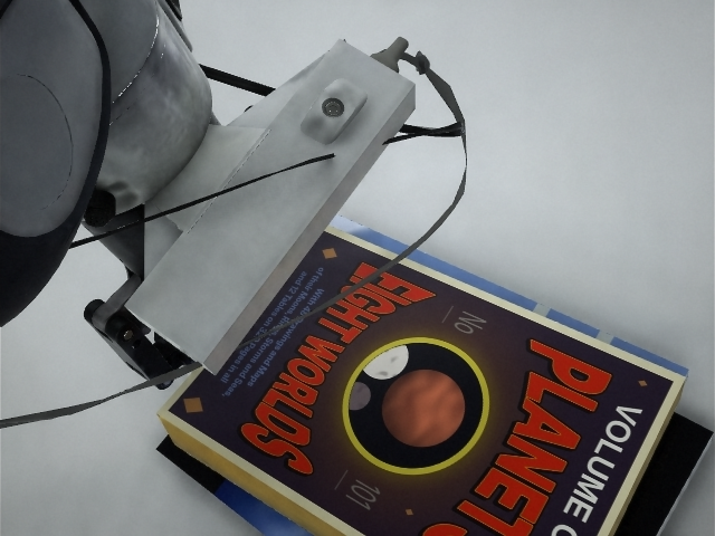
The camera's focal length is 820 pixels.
[request] Depth estimate for point <32, 236>, please. I need it in centimetres. Number only.
[reply] 20.4
[request] Can you tell me which is farther away, point <96, 150> or point <212, 232>?
[reply] point <212, 232>
[request] How far into the scene is point <69, 97>, counting from the camera? I need it in centimetres. Number only.
[reply] 21.7
[request] Estimate the distance from the camera to point <236, 21>. I need it in centimetres. Number only.
[reply] 61.4
[request] Give me the range from the camera to point <559, 453>. I need it in centimetres. Number only.
[reply] 33.5
[request] What's the distance to point <558, 508> from the camera position? I need it in centimetres. Number only.
[reply] 32.4
[request] What's the 3D distance point <236, 21> to point <212, 232>? I need it in centimetres. Number only.
[reply] 36.4
